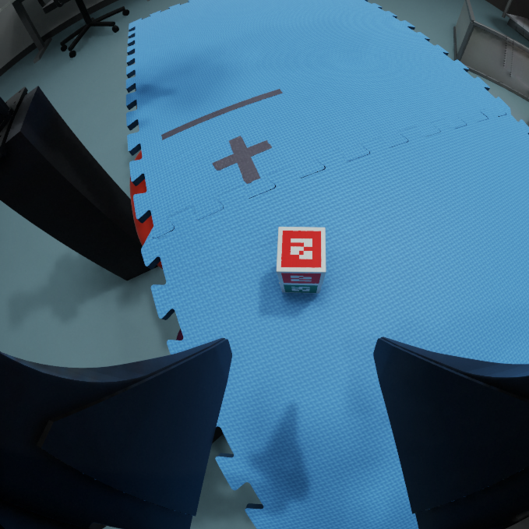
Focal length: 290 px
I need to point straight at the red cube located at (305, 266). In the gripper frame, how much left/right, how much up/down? 0.3cm right and 1.7cm down
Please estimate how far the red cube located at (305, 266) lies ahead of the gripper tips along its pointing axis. 7.9cm
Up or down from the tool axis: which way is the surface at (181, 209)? down
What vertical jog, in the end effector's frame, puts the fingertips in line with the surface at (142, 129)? 5.1cm up
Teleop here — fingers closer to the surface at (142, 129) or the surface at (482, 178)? the surface at (482, 178)
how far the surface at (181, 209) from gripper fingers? 22.4cm
